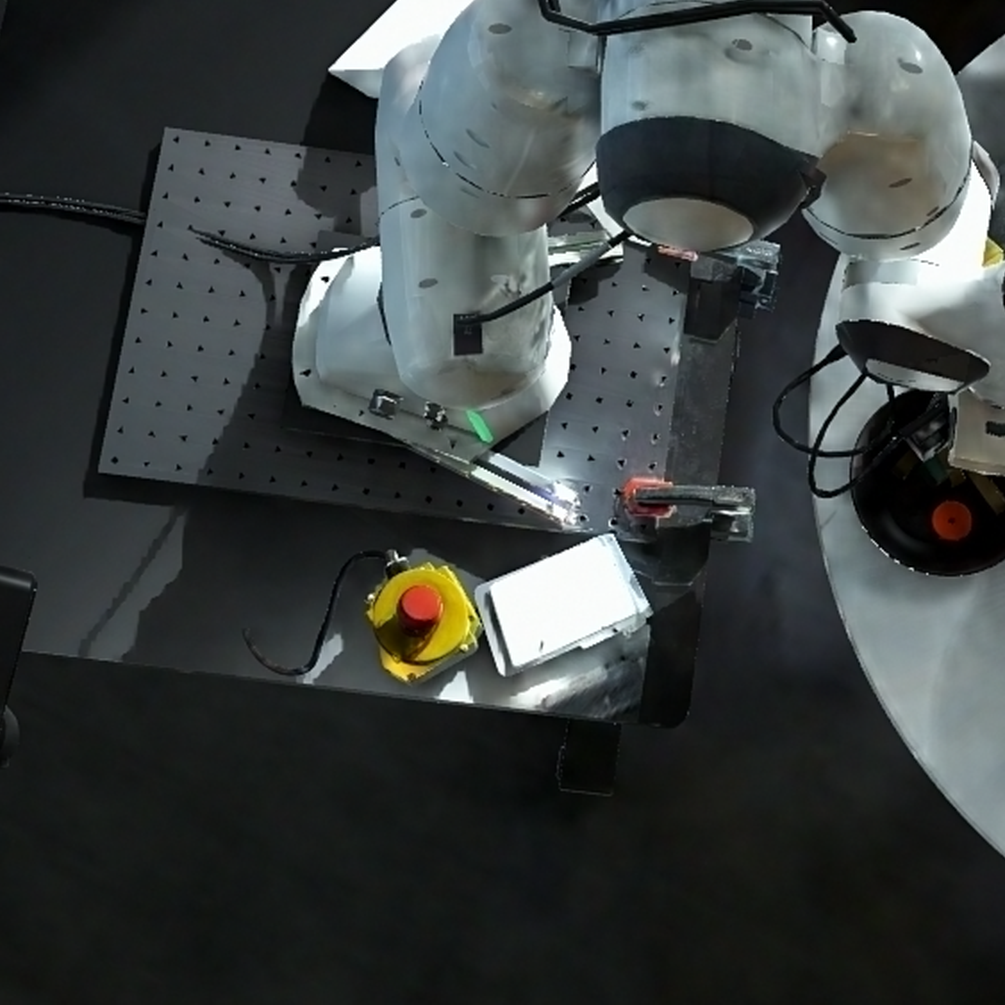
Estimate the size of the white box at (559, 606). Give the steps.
True span: about 12.8 cm
Opposite edges: (487, 637), (634, 576)
Span in the image = sqrt((634 - 487)^2 + (637 - 576)^2) = 159 px
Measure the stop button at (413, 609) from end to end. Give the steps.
True span: about 10.0 cm
Opposite edges: (385, 559), (446, 668)
Span in the image = sqrt((446 - 385)^2 + (668 - 559)^2) = 125 px
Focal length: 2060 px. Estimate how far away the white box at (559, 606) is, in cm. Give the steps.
Depth = focal length * true span / span in the image = 2060 * 12.8 / 159 = 165.8 cm
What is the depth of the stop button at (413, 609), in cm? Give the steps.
Depth = focal length * true span / span in the image = 2060 * 10.0 / 125 = 164.8 cm
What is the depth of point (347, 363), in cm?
160.8
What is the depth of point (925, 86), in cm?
111.0
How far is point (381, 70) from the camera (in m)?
1.70
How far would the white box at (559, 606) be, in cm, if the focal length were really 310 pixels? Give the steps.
Depth = focal length * true span / span in the image = 310 * 12.8 / 159 = 25.0 cm
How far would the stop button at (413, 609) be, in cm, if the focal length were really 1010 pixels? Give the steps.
Depth = focal length * true span / span in the image = 1010 * 10.0 / 125 = 80.8 cm
